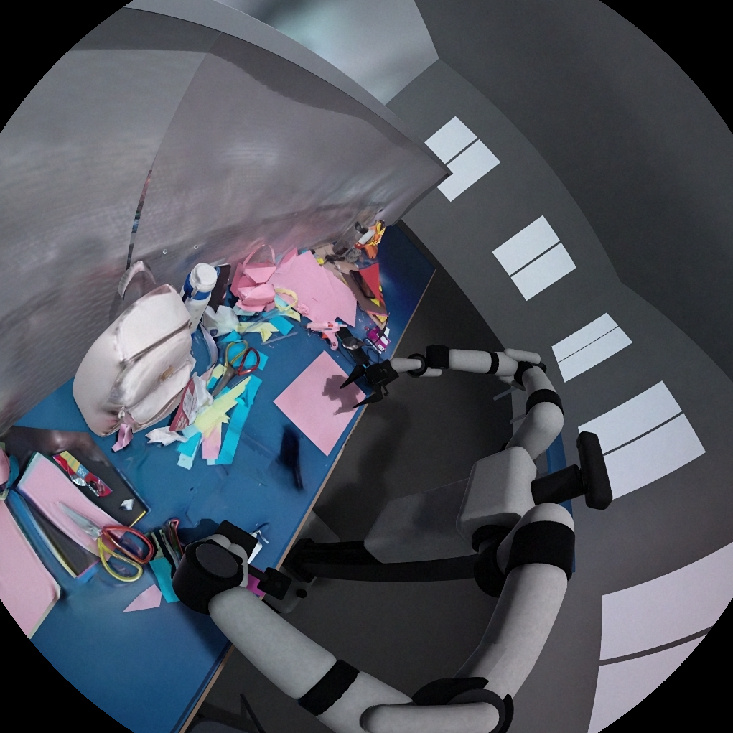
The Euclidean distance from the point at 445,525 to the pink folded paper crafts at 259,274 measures 77 centimetres.
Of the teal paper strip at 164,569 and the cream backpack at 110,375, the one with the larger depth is the teal paper strip.
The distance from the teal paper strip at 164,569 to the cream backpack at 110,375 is 37 centimetres.
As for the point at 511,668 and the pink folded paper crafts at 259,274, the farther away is the pink folded paper crafts at 259,274.
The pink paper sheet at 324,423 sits 84 centimetres from the camera.
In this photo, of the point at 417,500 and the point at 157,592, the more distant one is the point at 417,500.
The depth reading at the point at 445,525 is 50 centimetres.
